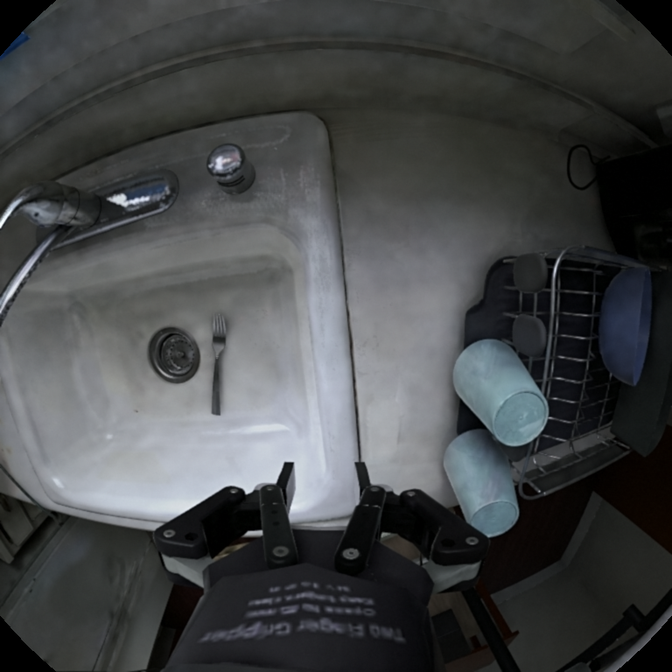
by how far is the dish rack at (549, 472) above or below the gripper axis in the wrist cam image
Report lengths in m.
0.106 metres down
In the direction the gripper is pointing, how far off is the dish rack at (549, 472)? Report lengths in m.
0.143 metres
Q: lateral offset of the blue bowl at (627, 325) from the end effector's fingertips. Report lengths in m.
0.357 metres right
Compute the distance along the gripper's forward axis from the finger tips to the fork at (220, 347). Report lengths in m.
0.334 metres
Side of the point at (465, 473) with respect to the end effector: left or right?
right
